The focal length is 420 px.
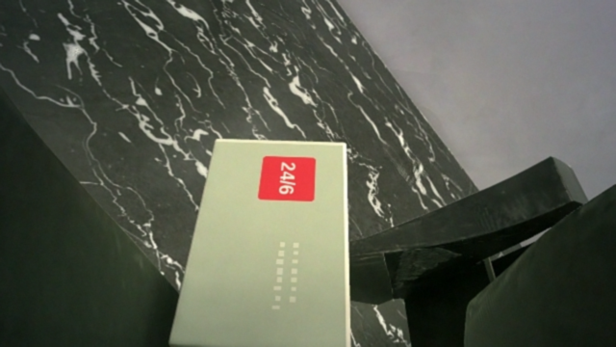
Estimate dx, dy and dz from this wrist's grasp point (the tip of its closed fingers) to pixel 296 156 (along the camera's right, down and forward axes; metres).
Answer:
(-0.006, -0.029, 0.014)

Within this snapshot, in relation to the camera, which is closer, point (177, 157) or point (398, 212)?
point (177, 157)

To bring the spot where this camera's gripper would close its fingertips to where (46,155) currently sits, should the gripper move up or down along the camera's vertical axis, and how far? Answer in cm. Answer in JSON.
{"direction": "up", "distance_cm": 2.7}

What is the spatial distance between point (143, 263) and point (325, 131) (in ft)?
1.32

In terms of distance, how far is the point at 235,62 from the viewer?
1.425 ft

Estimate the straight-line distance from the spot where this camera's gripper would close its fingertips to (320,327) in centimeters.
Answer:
1.3

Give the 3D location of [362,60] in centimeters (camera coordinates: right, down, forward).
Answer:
(8.0, -16.6, 62.2)

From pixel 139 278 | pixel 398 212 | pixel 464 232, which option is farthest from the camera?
pixel 398 212

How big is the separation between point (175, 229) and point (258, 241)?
219mm

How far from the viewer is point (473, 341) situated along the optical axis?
0.299ft

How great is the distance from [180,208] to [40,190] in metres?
0.27

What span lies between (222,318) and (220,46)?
1.282ft

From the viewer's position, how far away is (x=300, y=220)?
0.10 meters

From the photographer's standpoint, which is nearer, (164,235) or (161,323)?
(161,323)

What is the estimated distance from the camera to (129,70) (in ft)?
1.13

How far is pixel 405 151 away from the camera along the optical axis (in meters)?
0.56

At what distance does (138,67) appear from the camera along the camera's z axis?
0.35 m

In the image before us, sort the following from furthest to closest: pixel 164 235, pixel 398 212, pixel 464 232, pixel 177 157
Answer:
pixel 398 212 > pixel 177 157 > pixel 164 235 > pixel 464 232

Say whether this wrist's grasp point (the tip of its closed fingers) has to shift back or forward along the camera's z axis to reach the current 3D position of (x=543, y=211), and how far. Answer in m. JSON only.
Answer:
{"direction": "forward", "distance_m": 0.059}

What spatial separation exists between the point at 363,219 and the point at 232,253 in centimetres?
34.7

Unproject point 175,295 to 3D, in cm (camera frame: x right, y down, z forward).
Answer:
(-2.9, 2.7, 9.4)

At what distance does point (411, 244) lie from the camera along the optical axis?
0.17 meters

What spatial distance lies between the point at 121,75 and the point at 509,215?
0.982 ft

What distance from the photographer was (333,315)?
83 millimetres

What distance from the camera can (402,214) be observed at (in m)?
0.48

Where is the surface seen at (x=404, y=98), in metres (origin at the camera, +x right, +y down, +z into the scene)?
(0.147, -0.113, 0.643)

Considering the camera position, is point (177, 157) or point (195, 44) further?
point (195, 44)
